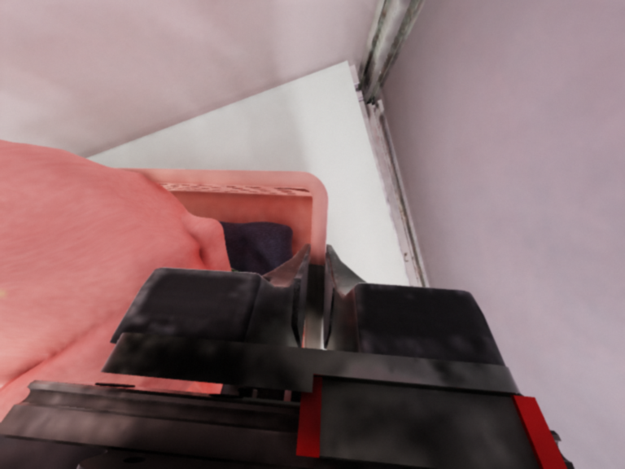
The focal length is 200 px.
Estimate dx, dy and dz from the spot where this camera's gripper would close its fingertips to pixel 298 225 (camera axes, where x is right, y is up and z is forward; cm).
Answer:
(-1.9, 1.5, 6.4)

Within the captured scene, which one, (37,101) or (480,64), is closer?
(480,64)

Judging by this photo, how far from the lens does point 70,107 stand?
0.18 m

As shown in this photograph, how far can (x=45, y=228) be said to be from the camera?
7.3 cm

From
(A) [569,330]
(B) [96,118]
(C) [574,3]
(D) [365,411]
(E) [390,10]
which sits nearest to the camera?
(D) [365,411]

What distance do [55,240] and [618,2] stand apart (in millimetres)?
218

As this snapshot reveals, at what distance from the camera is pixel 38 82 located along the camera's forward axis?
0.15 metres

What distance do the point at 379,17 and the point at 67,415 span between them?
0.28 meters

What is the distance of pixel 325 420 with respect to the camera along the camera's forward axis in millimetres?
25

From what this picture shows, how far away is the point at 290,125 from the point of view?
23.9 cm

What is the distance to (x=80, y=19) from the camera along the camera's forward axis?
12.5 cm

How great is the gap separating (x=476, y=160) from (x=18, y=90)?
0.36 m

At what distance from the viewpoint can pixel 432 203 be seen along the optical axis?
0.23 m

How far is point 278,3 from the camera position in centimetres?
15.1

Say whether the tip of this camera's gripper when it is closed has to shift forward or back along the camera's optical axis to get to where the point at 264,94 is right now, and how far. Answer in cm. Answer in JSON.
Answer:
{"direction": "forward", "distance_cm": 9.1}

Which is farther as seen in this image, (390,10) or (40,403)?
(390,10)

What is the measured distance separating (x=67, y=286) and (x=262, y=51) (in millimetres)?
227

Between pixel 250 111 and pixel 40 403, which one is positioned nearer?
pixel 40 403

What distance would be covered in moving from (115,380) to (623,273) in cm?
21.4

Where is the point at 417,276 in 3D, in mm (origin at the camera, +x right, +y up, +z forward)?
(163, -65, 313)

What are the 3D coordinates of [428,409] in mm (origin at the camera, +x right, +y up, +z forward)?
(15, -23, 26)

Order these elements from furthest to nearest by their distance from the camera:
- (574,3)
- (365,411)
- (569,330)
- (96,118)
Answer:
(96,118) > (569,330) > (574,3) > (365,411)

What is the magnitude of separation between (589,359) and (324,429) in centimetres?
18.7

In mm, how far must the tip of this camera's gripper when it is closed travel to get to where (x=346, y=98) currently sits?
188

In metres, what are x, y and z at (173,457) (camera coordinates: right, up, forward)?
(-0.019, -0.030, 0.027)

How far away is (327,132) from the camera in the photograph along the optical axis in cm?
23.8

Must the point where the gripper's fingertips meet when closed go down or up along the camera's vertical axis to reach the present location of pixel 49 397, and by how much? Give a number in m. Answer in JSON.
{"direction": "down", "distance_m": 0.020}
